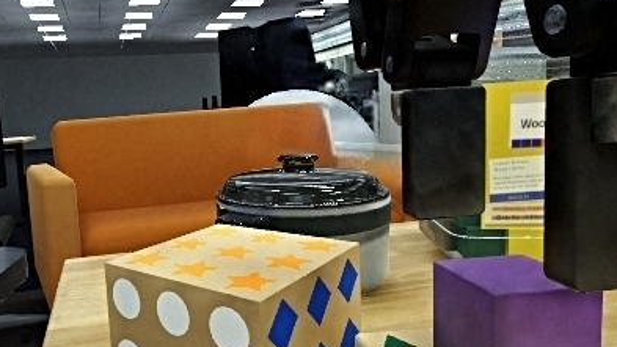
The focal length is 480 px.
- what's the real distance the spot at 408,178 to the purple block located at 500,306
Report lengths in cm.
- Close to 4.3 centimeters.
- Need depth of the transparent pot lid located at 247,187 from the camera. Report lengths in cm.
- Roughly 32.3 centimeters from the viewpoint.
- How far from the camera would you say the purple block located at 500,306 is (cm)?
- Its depth is about 12.0 centimeters.
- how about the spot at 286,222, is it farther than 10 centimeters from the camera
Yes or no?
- yes
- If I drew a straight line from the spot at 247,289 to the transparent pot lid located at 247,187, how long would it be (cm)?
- About 18.2 centimeters, straight-line.
